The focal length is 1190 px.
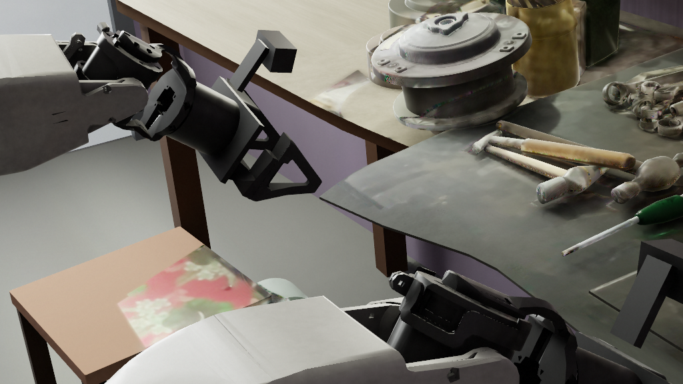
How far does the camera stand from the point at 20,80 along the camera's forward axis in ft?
3.130

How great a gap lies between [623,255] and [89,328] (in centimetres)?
119.4

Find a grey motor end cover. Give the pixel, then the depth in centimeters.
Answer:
(431, 65), 147.8 centimeters

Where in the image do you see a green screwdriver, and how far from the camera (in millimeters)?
(666, 215), 1212 millimeters

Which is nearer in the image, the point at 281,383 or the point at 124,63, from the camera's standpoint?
the point at 281,383

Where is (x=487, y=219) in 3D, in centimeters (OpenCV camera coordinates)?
(15.6, 3.0, 126.6)

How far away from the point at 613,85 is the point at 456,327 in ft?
3.275

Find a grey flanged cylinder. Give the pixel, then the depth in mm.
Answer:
(479, 117), 1479 mm

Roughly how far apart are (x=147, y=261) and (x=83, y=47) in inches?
50.68

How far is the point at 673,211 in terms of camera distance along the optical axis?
1.214m

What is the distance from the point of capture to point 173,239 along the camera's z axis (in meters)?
2.375

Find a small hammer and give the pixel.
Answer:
(592,154)

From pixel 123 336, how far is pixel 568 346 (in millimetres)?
1555

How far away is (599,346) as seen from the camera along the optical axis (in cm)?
67.9

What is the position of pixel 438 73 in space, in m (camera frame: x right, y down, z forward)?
(0.119, -0.145, 1.451)

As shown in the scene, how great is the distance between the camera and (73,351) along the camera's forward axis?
6.702 feet

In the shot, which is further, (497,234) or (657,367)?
(497,234)

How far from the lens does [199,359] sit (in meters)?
0.539

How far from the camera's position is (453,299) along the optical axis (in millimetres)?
567

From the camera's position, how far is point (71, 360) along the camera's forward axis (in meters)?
2.020

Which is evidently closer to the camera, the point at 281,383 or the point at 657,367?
the point at 281,383
